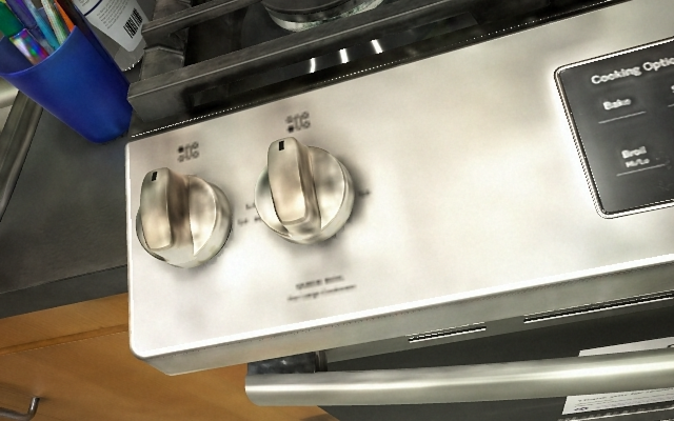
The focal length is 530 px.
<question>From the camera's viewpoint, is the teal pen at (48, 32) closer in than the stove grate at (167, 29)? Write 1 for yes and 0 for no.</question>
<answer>0</answer>
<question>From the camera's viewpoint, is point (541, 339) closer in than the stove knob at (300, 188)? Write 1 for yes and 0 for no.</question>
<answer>0</answer>
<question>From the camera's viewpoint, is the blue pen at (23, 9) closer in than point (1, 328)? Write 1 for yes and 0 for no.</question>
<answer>1</answer>
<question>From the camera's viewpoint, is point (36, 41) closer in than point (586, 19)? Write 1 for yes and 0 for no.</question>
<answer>0</answer>
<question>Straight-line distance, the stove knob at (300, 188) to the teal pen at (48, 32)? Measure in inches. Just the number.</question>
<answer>12.8</answer>
